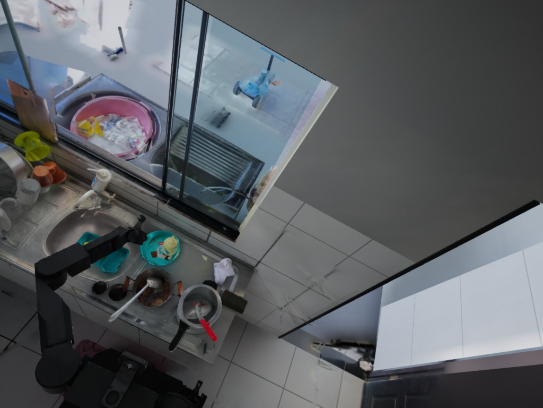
The sliding window at (82,151) has a depth from the camera of 1.5 m.
The metal skimmer at (152,282) has a depth from the camera of 1.5 m.
The orange mug at (44,181) has a depth from the camera of 1.4 m.
